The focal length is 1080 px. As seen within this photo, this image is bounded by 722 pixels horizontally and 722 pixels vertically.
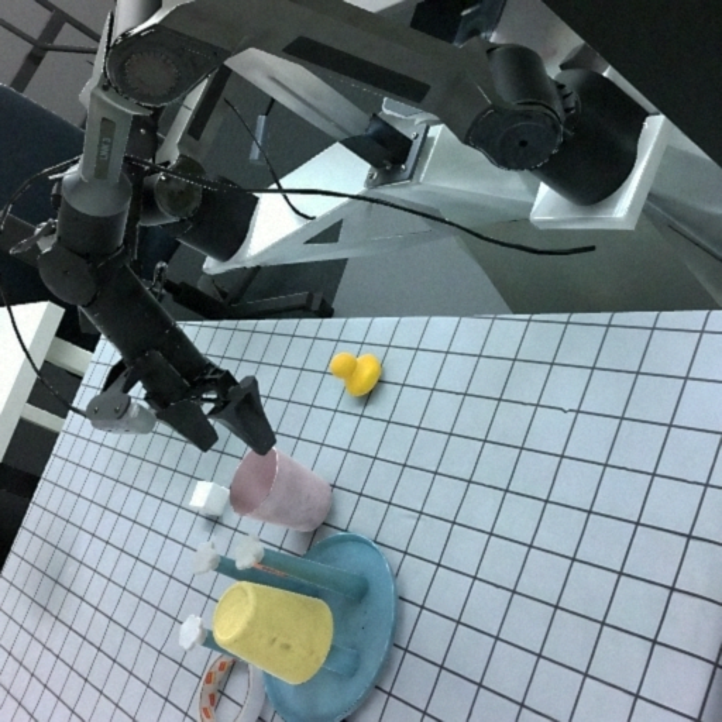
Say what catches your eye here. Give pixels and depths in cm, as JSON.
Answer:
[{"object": "white block", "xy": [209, 502], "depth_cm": 123.0}, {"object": "yellow duck", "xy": [368, 370], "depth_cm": 111.0}, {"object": "white tape roll", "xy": [216, 669], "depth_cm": 110.7}, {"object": "yellow cup", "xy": [272, 636], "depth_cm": 89.4}, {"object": "pink cup", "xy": [272, 495], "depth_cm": 104.0}]

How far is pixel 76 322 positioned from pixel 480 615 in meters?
1.624

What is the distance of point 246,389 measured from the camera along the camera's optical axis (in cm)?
97.3

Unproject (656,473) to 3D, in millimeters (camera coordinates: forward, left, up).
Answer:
(815, -223, -85)

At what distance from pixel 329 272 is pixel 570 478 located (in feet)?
6.043

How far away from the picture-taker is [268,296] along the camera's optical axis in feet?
9.357

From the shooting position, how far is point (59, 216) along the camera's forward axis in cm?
91.1

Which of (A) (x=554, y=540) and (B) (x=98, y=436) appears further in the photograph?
(B) (x=98, y=436)

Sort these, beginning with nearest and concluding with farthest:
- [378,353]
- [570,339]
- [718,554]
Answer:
[718,554]
[570,339]
[378,353]

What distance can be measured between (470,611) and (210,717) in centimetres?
34.5

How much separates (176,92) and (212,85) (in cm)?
59.6

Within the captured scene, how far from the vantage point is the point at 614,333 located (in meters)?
0.905

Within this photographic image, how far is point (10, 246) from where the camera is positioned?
6.977 feet

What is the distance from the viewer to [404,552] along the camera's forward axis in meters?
0.988

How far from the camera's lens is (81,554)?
1463 mm

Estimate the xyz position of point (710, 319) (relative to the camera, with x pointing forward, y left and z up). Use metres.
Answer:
(0.837, -0.271, 0.032)

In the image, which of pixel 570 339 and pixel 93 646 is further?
pixel 93 646

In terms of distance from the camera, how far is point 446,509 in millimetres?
969
